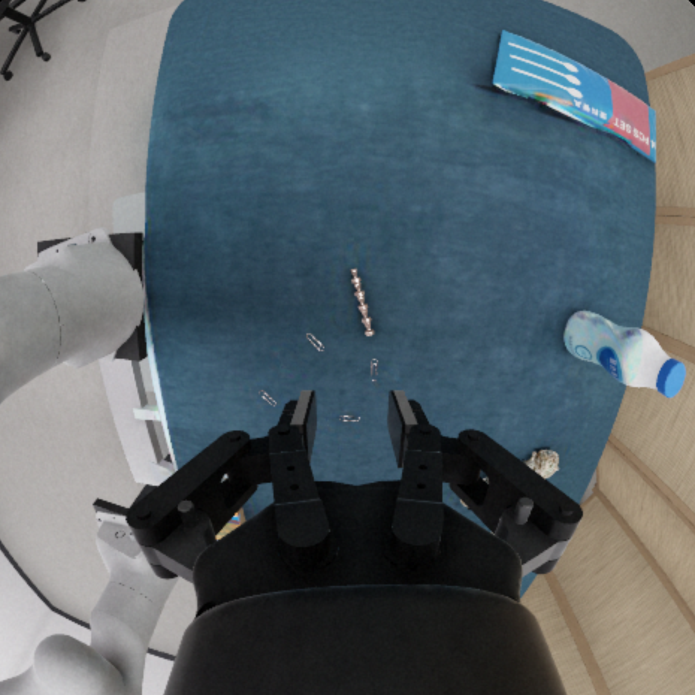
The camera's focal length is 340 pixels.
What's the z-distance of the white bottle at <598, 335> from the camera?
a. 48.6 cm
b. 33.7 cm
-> b
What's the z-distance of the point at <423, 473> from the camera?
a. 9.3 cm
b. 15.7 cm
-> a
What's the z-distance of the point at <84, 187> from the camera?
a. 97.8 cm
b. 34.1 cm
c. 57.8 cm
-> a
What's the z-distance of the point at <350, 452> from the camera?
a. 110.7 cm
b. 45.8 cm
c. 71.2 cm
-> b
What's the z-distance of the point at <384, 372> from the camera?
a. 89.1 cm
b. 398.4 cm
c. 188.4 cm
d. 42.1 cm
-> d
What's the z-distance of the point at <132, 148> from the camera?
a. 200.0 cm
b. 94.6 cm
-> b
